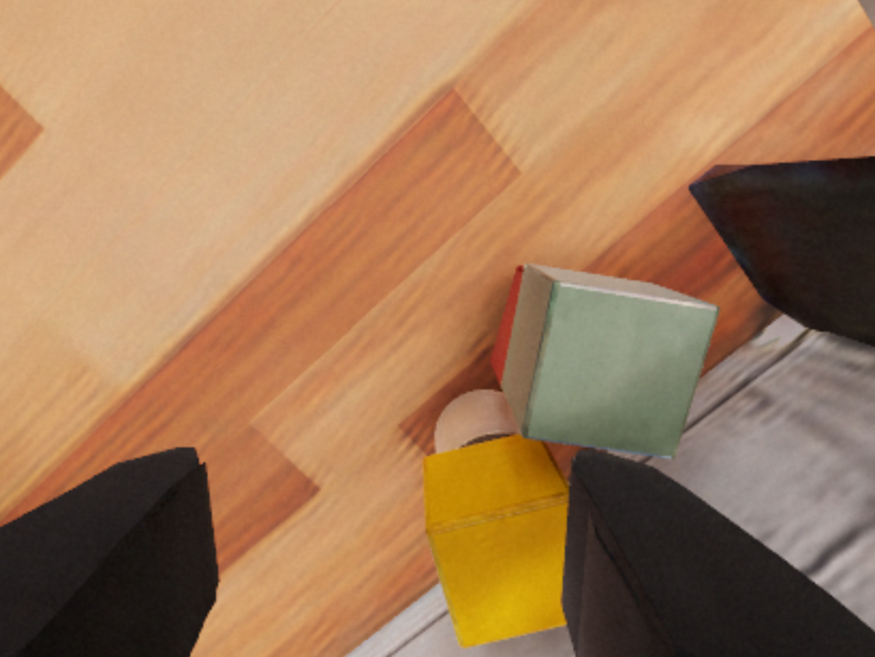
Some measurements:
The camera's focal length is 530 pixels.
> What's the lateral misalignment of the green block at column 559, row 390 relative to the jaws (m)?
right 0.029
> How far in front of the tool tip does the green block at column 559, row 390 sit along the approach axis, ignoring sideways offset (m)?
0.019
> Determine the axial distance between the fingertips and the spot at pixel column 206, row 405. (in m)
0.076
> Report the green block at column 559, row 390's offset above or below the gripper's aim line in the end effector's frame. (in m)
up 0.013
